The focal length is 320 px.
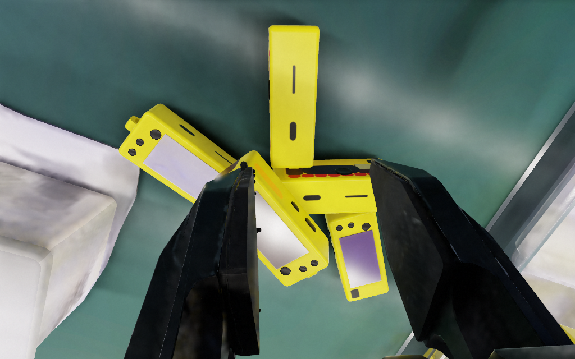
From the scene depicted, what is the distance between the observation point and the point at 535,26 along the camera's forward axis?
156 mm

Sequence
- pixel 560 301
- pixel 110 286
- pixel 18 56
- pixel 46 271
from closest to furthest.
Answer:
pixel 46 271 < pixel 18 56 < pixel 110 286 < pixel 560 301

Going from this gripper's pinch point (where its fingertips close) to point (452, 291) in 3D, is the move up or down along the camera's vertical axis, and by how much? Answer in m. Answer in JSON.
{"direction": "down", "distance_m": 0.024}

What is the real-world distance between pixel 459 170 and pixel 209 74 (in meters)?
0.147

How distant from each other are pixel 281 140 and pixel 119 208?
0.102 metres

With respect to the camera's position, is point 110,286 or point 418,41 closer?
point 418,41

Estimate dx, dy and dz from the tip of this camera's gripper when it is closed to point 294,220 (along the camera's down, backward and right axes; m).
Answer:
(0.021, -0.034, -0.004)

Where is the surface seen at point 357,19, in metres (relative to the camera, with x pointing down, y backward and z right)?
(-0.074, -0.150, 0.033)

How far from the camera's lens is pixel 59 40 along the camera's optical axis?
0.145 metres

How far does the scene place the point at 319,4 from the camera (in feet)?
0.480

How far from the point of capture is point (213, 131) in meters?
0.167

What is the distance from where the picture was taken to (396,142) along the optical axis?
17.7cm

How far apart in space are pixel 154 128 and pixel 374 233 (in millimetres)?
122

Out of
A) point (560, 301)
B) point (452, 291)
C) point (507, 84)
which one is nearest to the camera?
point (452, 291)

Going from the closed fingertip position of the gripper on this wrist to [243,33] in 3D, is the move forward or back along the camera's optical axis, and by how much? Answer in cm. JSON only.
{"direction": "forward", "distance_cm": 4.3}

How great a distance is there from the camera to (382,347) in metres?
0.246

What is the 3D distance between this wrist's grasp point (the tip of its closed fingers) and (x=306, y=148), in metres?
0.043

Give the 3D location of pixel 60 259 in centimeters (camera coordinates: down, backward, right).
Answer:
(3.4, -13.8, -9.6)

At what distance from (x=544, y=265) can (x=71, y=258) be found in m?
0.263

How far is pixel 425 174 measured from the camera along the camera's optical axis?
0.079 meters

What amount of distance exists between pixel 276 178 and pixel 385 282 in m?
0.098

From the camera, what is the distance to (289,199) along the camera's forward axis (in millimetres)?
147

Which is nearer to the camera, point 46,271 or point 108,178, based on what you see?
point 46,271

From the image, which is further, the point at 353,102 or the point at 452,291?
the point at 353,102

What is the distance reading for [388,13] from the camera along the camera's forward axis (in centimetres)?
15.0

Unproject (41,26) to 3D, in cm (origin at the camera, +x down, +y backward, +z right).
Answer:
(-6.7, -14.3, -10.8)

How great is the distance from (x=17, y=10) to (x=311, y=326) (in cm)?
24.1
